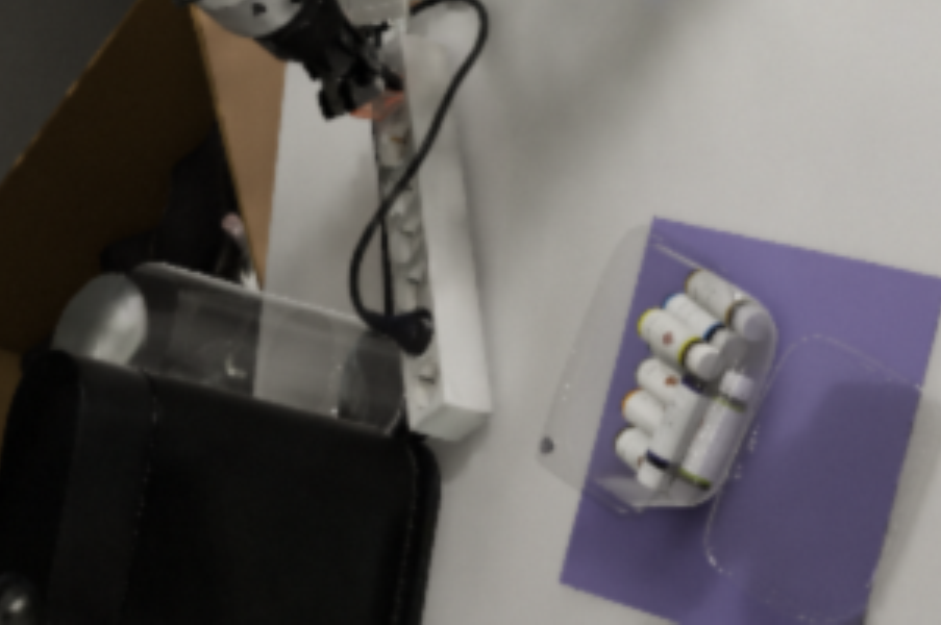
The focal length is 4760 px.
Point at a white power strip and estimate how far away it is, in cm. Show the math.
Location: (432, 235)
Edge pixels: (391, 279), (474, 269)
Size in pixels = sqrt((474 - 391)**2 + (279 - 269)**2) = 84 px
Real size ~ 6.2 cm
Depth = focal length * real size / size in pixels = 4760 * 6.2 / 84 = 351.3 cm
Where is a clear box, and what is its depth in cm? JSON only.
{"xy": [823, 432], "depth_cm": 304.0}
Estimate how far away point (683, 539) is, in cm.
317.5
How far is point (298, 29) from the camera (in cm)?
339.9
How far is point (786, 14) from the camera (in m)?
3.231
